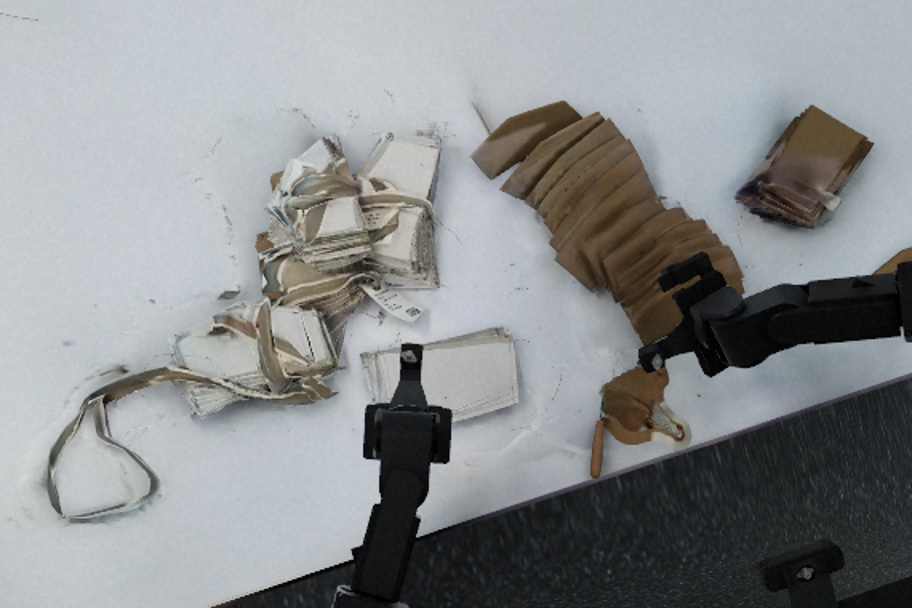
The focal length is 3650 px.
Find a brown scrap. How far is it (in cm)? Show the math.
Location: (631, 421)
Edges: (605, 427), (665, 403)
Apparent span = √((665 - 605)² + (427 - 403)²) = 65 px
True span ≈ 8.0 cm
Distance from the camera = focal length × true span / apparent span = 3650 × 8.0 / 65 = 449.2 cm
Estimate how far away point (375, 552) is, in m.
4.16
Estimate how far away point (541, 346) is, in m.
4.53
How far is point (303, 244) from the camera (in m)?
4.50
